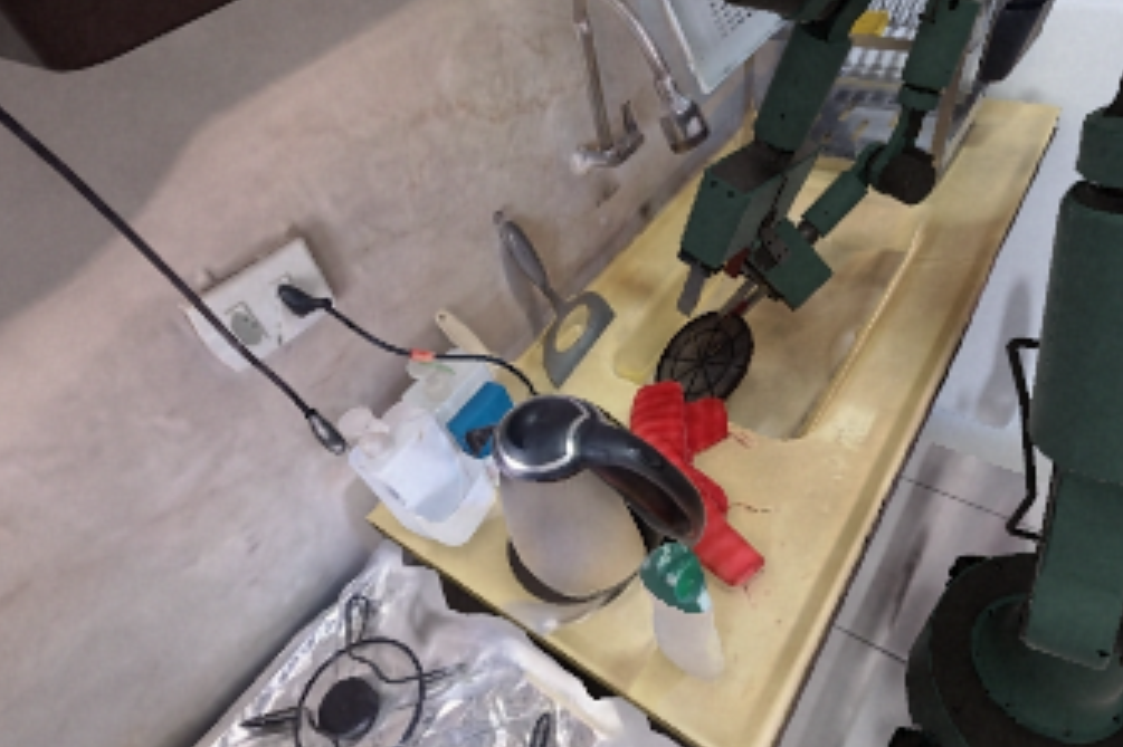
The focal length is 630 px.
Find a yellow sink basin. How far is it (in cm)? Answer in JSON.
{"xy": [869, 226], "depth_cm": 107.1}
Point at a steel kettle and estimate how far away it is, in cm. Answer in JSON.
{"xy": [581, 494], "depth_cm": 55.3}
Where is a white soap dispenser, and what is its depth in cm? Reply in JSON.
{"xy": [390, 457], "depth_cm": 64.7}
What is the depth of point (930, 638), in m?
1.157
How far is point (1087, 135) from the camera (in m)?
0.218
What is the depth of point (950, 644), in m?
1.145
